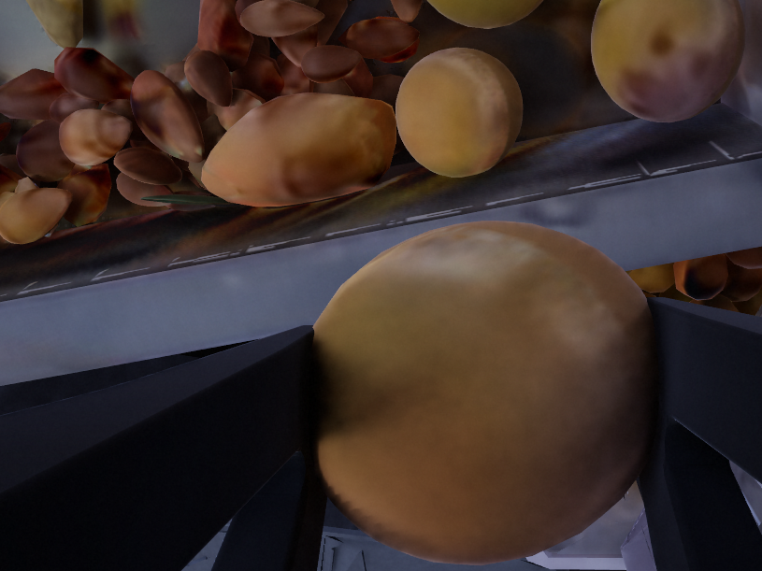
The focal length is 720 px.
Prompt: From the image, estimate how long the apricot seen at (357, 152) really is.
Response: 5.4 cm

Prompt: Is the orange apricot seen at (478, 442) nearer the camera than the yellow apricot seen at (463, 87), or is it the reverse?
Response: the orange apricot

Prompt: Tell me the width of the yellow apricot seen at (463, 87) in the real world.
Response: 3.5 cm

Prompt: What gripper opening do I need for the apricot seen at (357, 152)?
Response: 3.1 cm

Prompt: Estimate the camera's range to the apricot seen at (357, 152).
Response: 20.5 cm

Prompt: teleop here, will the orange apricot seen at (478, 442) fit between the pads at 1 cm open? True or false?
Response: false

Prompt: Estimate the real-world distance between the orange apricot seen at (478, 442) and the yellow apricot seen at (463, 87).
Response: 14.5 cm

